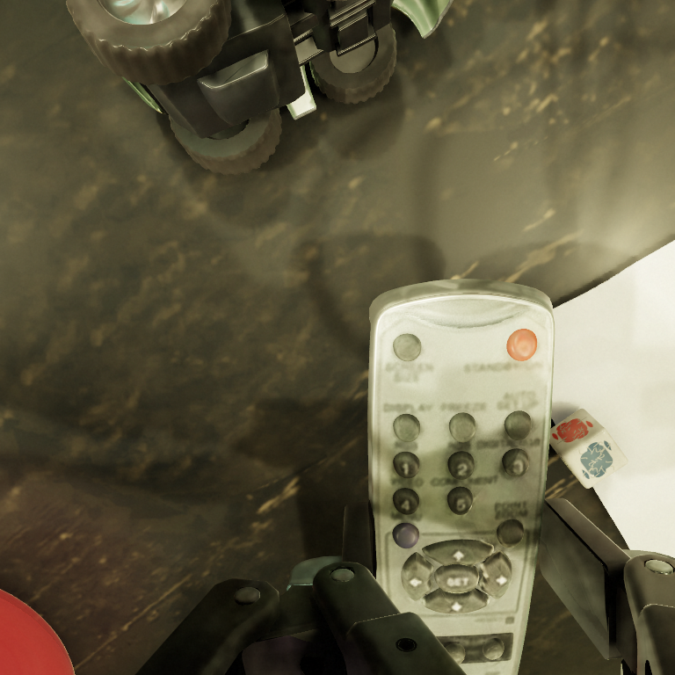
how far is the small white die at (x=599, y=448) from pixel (x=33, y=107) in real life
Round it. Reply in plain English.
Answer: I'd say 0.20 m.
how far is pixel (x=565, y=44) from pixel (x=614, y=338) in real life
Round it. Reply in plain English.
Answer: I'd say 0.09 m.
how far is pixel (x=621, y=77) from pixel (x=195, y=482) in real life
Round it. Reply in plain English.
Answer: I'd say 0.18 m.
how far is pixel (x=197, y=438) from pixel (x=93, y=538) in real life
Round it. Reply in plain English.
Answer: I'd say 0.06 m.
From the camera, how far is the small white die at (x=599, y=448)? Round it. Reply in plain English.
Answer: Around 0.18 m.
What's the distance from my viewpoint to pixel (x=33, y=107)? Round it. Reply in plain English.
Answer: Its depth is about 0.16 m.
depth of pixel (x=621, y=77)
Round it. Reply in plain English.
Answer: Maybe 0.17 m.
Compute the depth of pixel (x=93, y=538) in camera coordinates. Round it. Reply in plain English.
Answer: The depth is 0.21 m.
